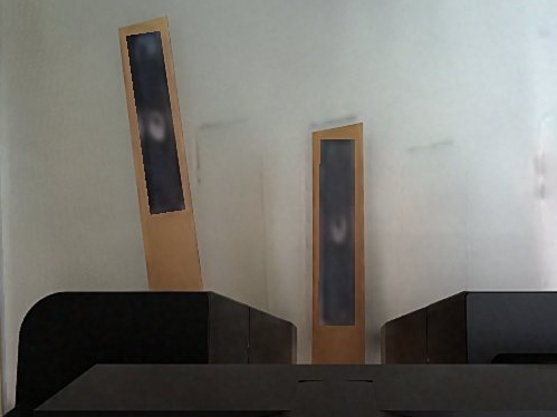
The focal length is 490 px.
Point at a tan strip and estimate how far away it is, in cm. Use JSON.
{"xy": [344, 258], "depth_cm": 14.5}
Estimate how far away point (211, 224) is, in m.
0.147
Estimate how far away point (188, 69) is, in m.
0.152
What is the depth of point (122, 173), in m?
0.149
